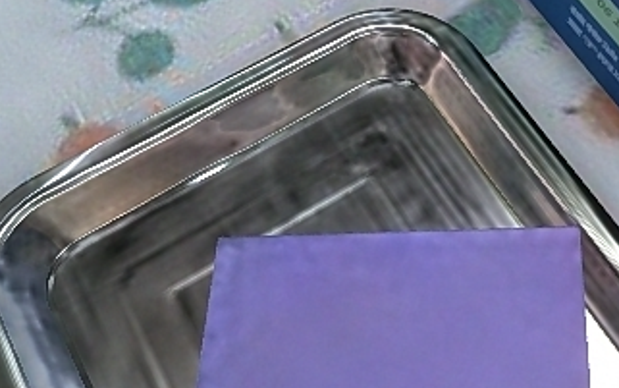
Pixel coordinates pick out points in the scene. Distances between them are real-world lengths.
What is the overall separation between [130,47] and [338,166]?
0.320ft

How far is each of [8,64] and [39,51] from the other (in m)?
0.01

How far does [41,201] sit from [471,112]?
5.65 inches

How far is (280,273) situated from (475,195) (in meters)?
0.13

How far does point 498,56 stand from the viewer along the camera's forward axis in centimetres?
27.3

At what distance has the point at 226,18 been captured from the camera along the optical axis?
0.970ft

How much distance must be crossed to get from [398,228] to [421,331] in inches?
4.67

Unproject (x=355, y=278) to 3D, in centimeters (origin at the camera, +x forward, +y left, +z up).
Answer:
(13.7, -0.9, -1.6)

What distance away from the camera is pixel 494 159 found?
9.69 inches

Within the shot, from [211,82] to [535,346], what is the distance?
0.19 metres

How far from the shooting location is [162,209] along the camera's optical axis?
264 millimetres

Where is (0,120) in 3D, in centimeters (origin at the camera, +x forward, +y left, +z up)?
(29.0, 11.1, 2.7)

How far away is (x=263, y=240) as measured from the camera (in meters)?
0.14

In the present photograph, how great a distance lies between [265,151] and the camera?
268 mm

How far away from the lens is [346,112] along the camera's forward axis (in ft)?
0.89

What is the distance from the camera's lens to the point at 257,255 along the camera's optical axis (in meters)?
0.14

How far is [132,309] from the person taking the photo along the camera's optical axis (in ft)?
0.82

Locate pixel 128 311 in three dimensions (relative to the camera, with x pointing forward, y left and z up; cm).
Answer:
(25.1, 5.7, -3.8)
